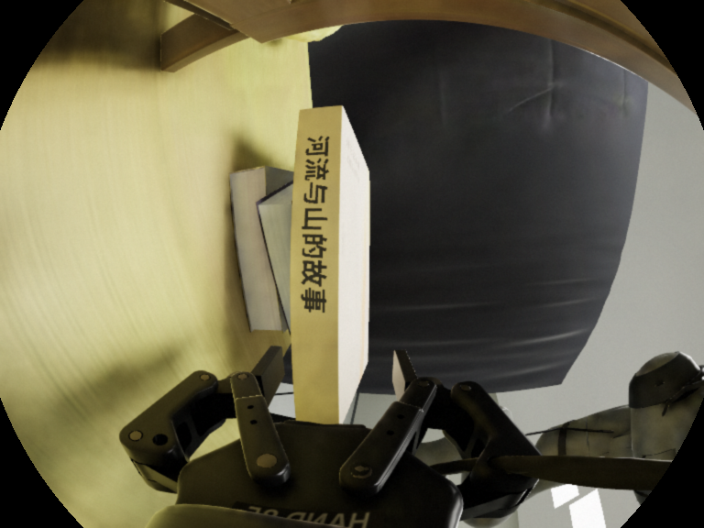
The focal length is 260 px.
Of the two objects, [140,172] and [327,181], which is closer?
[140,172]

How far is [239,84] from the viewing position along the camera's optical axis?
207mm

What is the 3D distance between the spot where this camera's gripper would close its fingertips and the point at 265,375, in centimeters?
5.2

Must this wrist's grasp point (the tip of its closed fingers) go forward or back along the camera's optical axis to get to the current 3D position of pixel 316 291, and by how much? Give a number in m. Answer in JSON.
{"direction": "forward", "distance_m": 0.030}

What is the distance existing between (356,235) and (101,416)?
0.826 feet

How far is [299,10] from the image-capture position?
0.250ft

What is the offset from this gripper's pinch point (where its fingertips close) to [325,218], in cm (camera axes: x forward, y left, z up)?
(3.0, 1.0, 9.2)

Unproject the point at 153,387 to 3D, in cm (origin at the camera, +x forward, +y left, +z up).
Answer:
(12.6, 13.4, -8.4)

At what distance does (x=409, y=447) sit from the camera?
0.078 m

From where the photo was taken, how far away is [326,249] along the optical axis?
18.5 centimetres

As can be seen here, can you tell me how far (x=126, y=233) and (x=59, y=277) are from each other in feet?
0.175

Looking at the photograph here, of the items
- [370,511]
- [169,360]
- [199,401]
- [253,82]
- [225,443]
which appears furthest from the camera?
[253,82]

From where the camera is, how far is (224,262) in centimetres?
21.6

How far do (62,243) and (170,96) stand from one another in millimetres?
127

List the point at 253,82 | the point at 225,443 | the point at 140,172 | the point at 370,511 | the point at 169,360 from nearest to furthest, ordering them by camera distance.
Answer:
the point at 370,511
the point at 140,172
the point at 169,360
the point at 225,443
the point at 253,82

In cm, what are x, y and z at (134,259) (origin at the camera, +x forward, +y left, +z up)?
(12.1, 13.5, 0.3)

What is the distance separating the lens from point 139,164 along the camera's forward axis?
4.63 inches

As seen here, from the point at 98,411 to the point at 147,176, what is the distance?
5.84 inches

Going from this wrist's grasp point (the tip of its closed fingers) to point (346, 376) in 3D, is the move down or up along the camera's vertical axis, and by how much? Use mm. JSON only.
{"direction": "down", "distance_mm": 38}

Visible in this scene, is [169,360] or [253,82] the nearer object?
[169,360]

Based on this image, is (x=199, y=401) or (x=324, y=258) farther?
(x=324, y=258)

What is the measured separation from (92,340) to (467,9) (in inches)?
10.01

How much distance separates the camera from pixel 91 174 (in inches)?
3.29

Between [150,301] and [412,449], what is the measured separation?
0.171m

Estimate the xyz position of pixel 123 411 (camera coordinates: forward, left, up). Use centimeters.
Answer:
(9.6, 14.0, -9.0)

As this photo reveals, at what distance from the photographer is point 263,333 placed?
0.284m

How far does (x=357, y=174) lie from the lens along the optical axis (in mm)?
256
